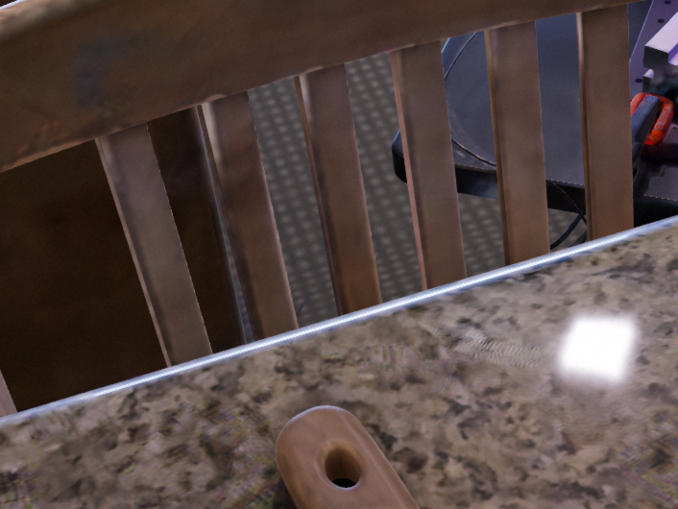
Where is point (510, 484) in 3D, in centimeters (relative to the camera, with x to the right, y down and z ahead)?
(5.6, 7.6, 43.3)

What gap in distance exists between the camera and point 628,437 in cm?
44.1

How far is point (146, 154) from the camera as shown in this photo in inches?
23.05

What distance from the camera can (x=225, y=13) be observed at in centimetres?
56.2

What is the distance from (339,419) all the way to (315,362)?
0.048m

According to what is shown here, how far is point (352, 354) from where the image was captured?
0.483 metres

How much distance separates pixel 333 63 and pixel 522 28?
0.295 feet

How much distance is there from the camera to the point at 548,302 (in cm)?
49.0

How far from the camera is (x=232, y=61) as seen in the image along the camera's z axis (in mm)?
573

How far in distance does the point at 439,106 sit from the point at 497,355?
180mm

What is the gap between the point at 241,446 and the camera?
18.05 inches

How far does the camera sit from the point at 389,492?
41.4 centimetres

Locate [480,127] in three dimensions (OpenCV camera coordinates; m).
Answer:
(0.100, -0.090, 0.926)

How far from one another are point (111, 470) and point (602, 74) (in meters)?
0.307

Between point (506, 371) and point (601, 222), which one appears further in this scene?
point (601, 222)

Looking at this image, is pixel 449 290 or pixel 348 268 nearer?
pixel 449 290

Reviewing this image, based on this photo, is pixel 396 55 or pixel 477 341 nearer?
pixel 477 341
